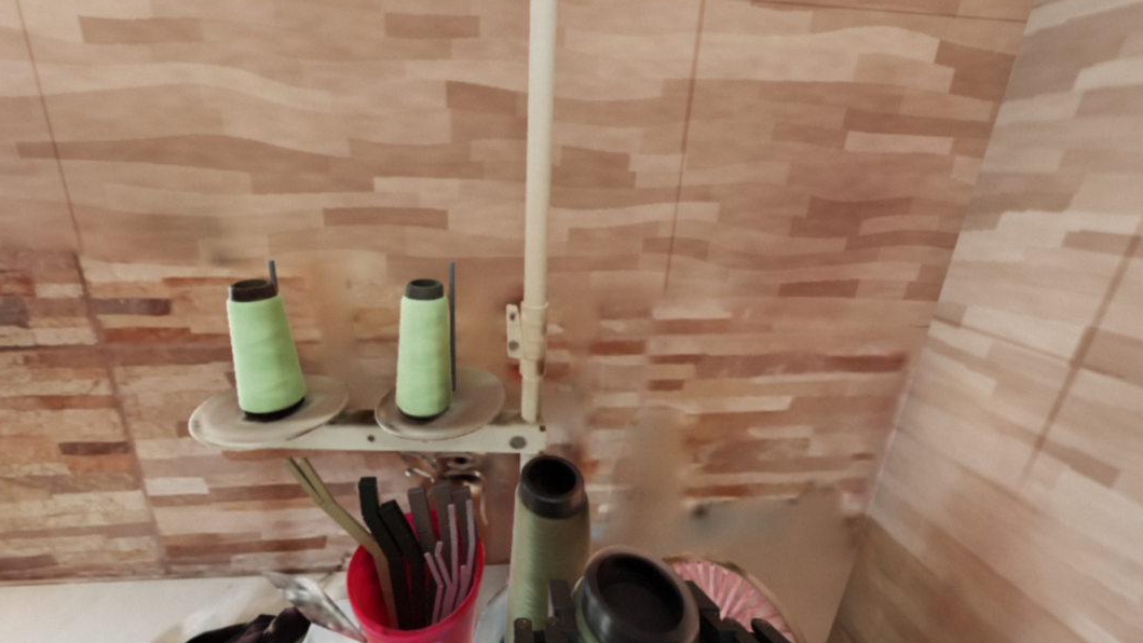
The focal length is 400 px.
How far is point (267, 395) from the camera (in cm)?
33.4
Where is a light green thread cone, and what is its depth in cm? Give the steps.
Position in the image: (263, 370)
Edge pixels: (257, 278), (275, 417)
Size in pixels = sqrt((275 - 257)^2 + (417 - 278)^2) = 140 px
Actual size ≈ 11.9 cm
Depth = focal length * actual size / size in pixels = 400 * 11.9 / 140 = 34.0 cm
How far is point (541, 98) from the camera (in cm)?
28.6
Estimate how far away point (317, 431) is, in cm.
34.9
